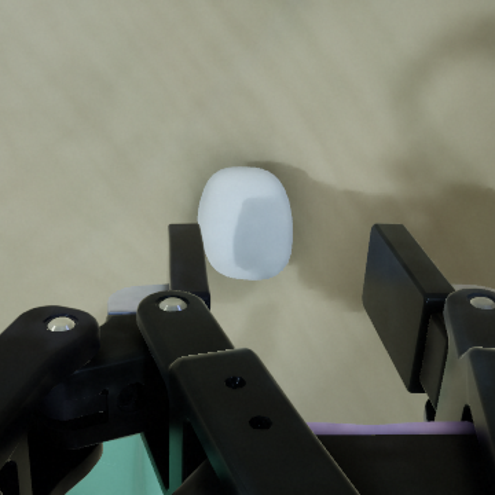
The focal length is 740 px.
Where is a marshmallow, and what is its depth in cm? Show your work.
Location: (256, 209)
Edges: (245, 166), (245, 279)
Size in the image = 279 − 166 = 113 px
True size ≈ 3.1 cm
Distance from the camera = focal length × true size / size in the image = 740 × 3.1 / 113 = 20.3 cm
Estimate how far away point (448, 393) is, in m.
0.117
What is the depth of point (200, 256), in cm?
14.8
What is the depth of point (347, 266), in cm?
23.2
